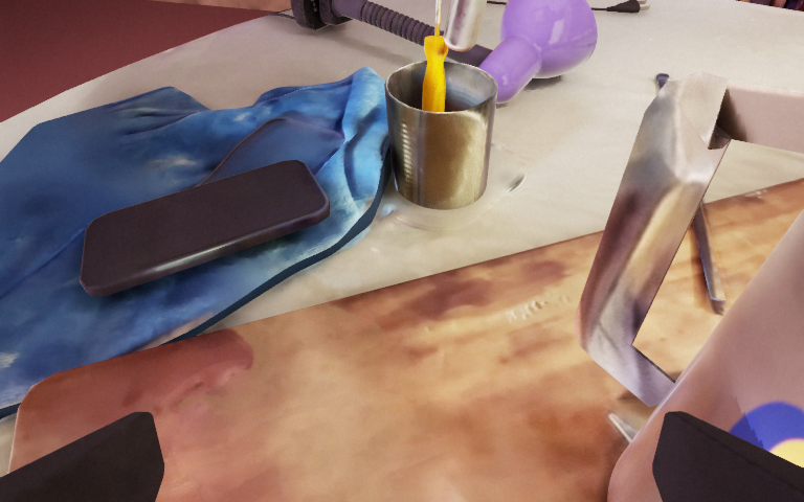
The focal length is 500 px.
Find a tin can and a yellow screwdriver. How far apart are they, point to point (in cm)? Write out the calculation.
Tin can: at (456, 155), depth ≈ 36.0 cm
Yellow screwdriver: at (438, 91), depth ≈ 38.3 cm
Difference in the image plane ≈ 5.5 cm
Depth difference = 38.3 - 36.0 = 2.3 cm
Straight-line distance = √(difference in the image plane² + depth difference²) = √(5.5² + 2.3²) = 6.0 cm
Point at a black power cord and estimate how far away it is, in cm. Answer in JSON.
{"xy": [630, 7], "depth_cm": 68.4}
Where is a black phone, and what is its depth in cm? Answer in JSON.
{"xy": [114, 252], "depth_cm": 31.3}
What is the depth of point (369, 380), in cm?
26.4
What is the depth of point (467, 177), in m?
0.379
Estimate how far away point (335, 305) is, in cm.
29.7
